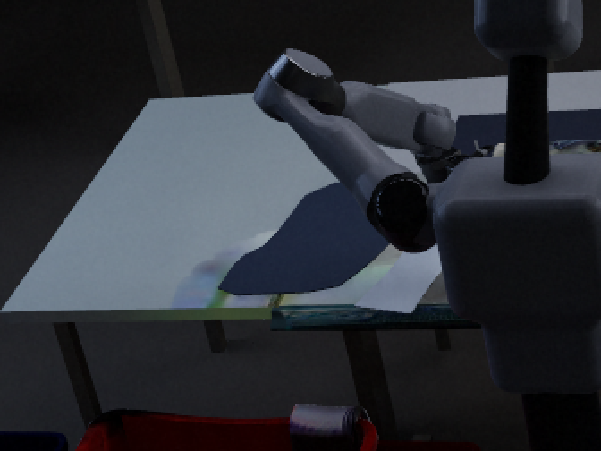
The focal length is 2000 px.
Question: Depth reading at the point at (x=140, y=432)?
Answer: 3.99m

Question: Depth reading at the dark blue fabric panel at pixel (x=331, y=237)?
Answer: 4.10m

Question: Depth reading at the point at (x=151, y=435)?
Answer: 3.99m

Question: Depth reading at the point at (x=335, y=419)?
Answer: 3.81m

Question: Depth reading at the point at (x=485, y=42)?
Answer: 3.06m

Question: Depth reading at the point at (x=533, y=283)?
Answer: 3.18m

